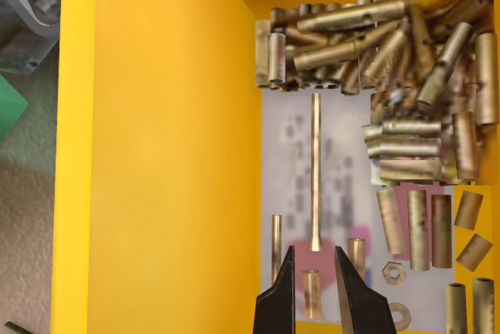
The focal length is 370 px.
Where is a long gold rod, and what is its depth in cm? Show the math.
Location: (315, 224)
Edges: (315, 93), (315, 251)
Size in pixels = 251 − 93 = 158 px
Real size ≈ 7.6 cm
Distance = focal length × real size / size in pixels = 370 × 7.6 / 158 = 17.8 cm
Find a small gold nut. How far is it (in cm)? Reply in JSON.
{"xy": [400, 269], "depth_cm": 16.9}
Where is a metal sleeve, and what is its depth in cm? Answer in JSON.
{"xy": [479, 309], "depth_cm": 15.9}
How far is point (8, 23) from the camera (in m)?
0.20
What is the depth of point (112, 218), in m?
0.09
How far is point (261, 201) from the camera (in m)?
0.19
